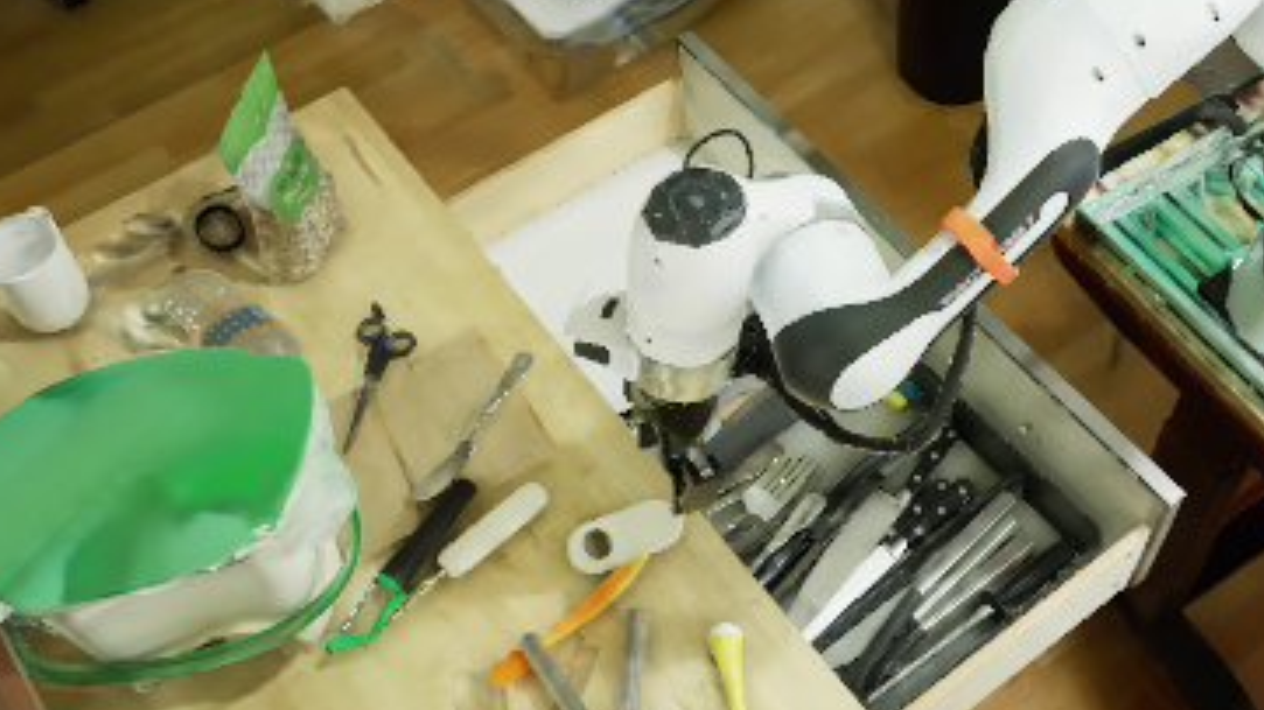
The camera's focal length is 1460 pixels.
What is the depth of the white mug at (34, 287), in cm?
136.5
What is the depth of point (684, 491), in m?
1.19
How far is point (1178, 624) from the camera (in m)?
2.04
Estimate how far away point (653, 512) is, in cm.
129.6
